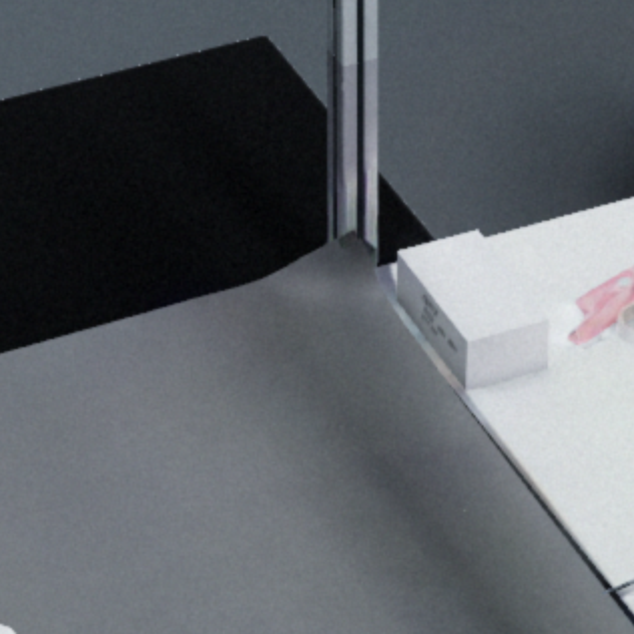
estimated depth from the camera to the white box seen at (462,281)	4.76m.
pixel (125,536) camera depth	4.51m.
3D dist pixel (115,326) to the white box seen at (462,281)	0.36m.
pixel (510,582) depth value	4.45m.
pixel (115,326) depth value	4.80m.
